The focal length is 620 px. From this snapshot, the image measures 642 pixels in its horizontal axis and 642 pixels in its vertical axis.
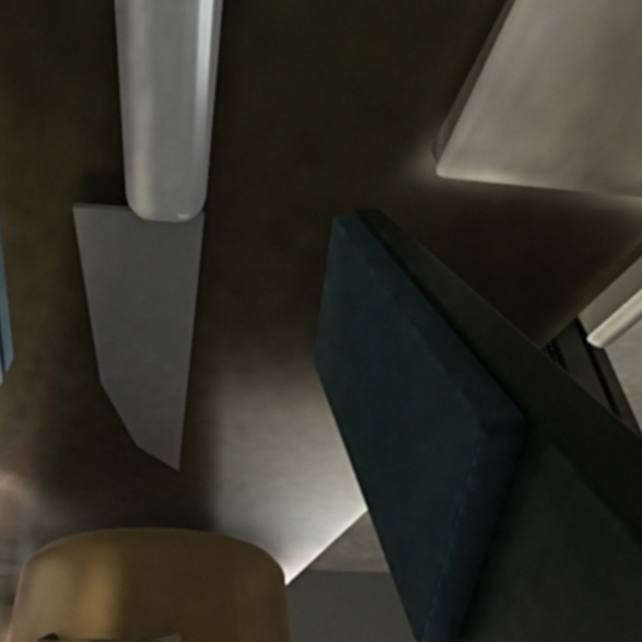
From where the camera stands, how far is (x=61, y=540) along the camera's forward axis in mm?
384

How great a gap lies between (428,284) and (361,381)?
0.01 metres

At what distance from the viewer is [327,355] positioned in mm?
84

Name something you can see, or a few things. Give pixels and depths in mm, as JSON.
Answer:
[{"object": "small pot", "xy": [166, 599], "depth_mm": 354}]

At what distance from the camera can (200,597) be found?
363 millimetres

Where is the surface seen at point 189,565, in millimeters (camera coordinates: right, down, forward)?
(-82, 148, 370)

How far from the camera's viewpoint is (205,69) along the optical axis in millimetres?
118

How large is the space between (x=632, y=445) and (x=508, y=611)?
0.047ft

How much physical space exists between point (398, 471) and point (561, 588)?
0.02 m

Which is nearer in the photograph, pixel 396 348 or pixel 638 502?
pixel 638 502

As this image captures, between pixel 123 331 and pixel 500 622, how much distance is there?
0.17 meters

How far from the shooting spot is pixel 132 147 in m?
0.13

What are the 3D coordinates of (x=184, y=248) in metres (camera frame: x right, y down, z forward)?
(-0.039, -0.021, 0.168)

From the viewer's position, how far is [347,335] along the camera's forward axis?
0.245ft

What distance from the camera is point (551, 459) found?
0.04 m

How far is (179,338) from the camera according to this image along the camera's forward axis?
8.09 inches
